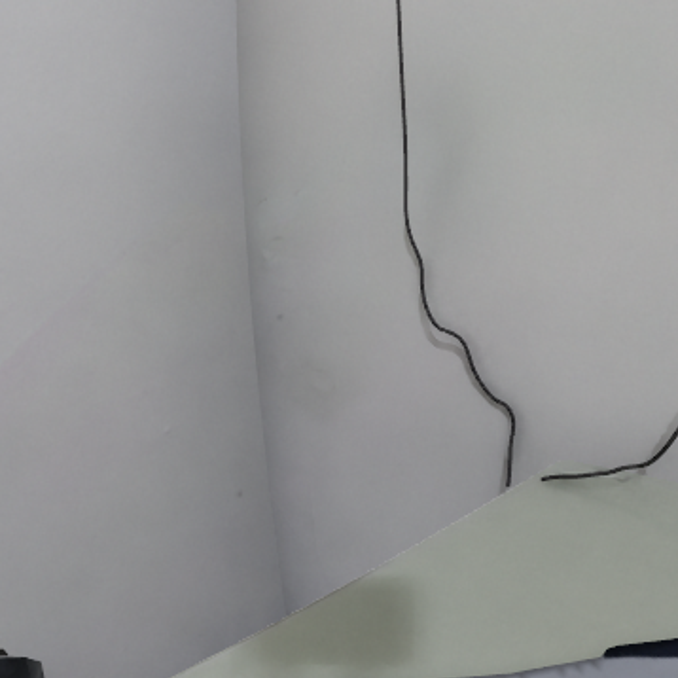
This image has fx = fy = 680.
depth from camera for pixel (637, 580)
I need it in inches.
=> 12.6 in
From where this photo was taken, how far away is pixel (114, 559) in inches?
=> 27.1 in
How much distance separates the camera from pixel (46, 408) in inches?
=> 24.9 in
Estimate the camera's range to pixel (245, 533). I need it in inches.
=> 32.0 in
